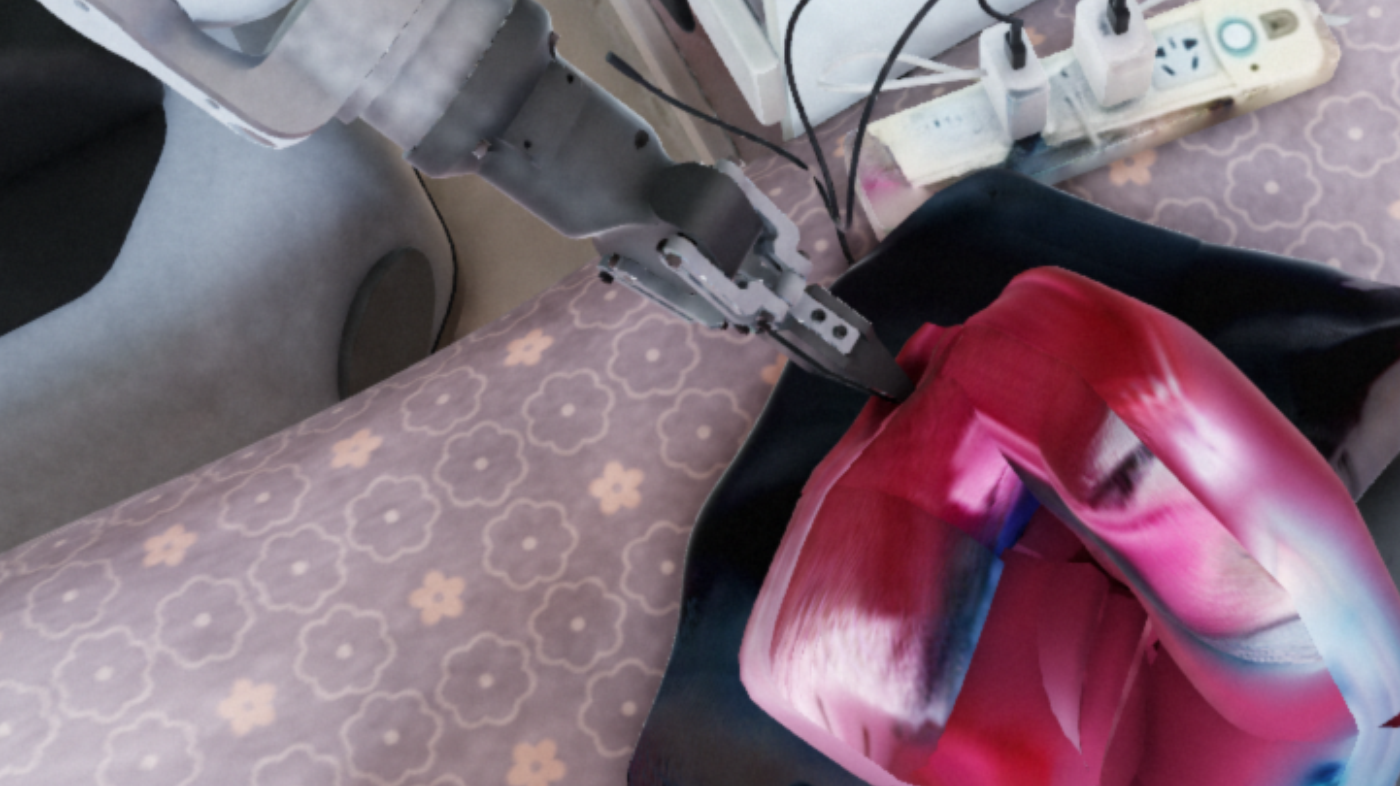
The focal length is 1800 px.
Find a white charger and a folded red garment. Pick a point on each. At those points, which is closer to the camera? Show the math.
White charger: pixel (1008, 70), depth ≈ 82.9 cm
Folded red garment: pixel (1131, 668), depth ≈ 63.2 cm
Compare the depths: 63.2 < 82.9
Closer: folded red garment
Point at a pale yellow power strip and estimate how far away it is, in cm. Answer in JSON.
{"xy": [931, 148], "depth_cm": 86.5}
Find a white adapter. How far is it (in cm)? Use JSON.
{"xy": [1129, 47], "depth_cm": 82.8}
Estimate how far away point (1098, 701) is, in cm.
61.9
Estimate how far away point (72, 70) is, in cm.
105.6
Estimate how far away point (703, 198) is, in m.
0.595
